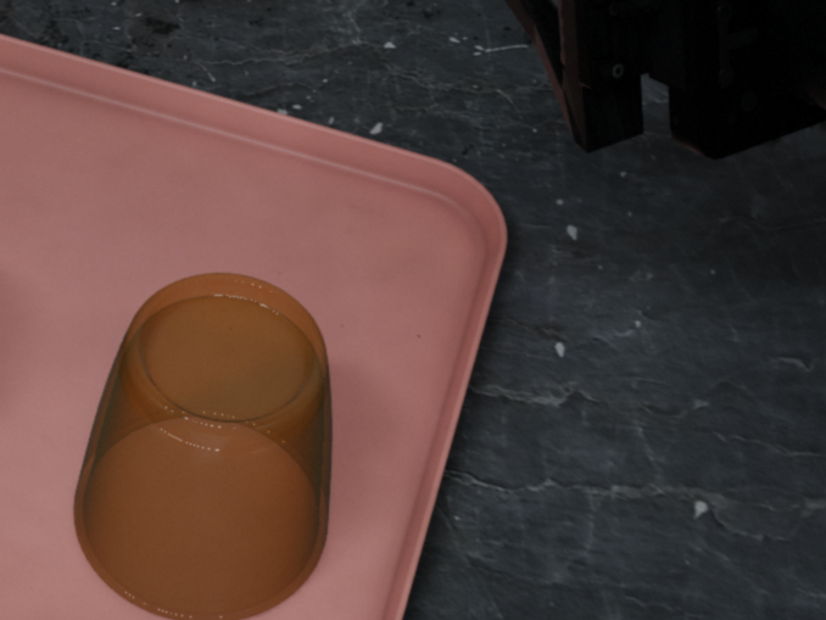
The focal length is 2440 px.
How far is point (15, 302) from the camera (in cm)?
85.8
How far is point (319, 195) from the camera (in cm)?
90.9
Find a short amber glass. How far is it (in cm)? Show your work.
Location: (249, 456)
Edge pixels: (174, 619), (259, 280)
Apparent span = sqrt((259 - 174)**2 + (619 - 280)**2) = 349 px
Actual span ~ 11.5 cm
Depth = focal length * actual span / apparent span = 2440 * 11.5 / 349 = 80.4 cm
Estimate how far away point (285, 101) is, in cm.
94.1
